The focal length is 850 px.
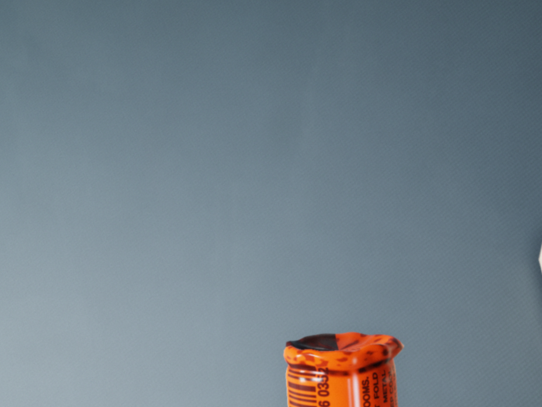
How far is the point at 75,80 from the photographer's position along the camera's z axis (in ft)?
0.90

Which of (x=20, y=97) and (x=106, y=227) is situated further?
(x=20, y=97)

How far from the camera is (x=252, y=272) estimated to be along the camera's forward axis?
23.8 cm

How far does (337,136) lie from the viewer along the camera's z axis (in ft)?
0.81

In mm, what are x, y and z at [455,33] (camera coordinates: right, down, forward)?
(53, -49, 247)

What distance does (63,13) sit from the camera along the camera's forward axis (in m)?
0.28

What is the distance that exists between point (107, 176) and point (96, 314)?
0.140 feet

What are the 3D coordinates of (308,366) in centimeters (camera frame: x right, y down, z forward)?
(0.6, 2.8, 14.4)

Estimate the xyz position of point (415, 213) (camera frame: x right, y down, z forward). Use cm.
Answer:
(3.9, 0.3, 23.3)

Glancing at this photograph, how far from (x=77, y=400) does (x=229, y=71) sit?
0.11 m

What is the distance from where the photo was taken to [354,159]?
9.52 inches

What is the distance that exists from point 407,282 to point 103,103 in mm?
111

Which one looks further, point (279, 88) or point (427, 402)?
point (279, 88)

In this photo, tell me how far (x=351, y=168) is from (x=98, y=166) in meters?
0.08

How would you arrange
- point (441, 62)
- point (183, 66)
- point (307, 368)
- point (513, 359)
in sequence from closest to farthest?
point (307, 368)
point (513, 359)
point (441, 62)
point (183, 66)

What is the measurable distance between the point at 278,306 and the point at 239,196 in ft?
0.11

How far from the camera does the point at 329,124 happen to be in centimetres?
24.7

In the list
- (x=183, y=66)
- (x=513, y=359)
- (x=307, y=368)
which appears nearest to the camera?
(x=307, y=368)

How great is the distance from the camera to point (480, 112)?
0.24 meters

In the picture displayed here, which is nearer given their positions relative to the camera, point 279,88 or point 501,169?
point 501,169

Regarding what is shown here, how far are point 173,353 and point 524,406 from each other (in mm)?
94

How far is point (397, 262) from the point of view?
0.23 meters

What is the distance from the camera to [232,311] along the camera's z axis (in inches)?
9.29
